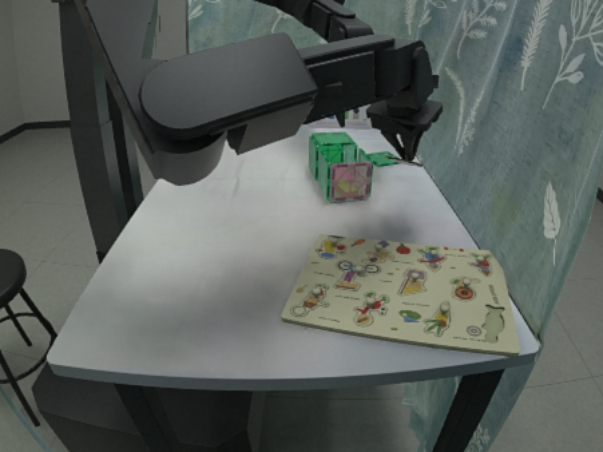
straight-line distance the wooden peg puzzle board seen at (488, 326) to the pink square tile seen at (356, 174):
37.4 cm.
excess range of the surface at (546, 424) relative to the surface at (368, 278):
49.1 cm.
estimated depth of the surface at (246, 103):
35.9 cm.
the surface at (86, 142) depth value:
73.0 cm.
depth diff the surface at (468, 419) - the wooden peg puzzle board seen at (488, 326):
8.0 cm.
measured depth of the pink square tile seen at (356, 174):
74.0 cm.
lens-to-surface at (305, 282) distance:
55.2 cm.
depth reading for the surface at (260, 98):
36.4 cm.
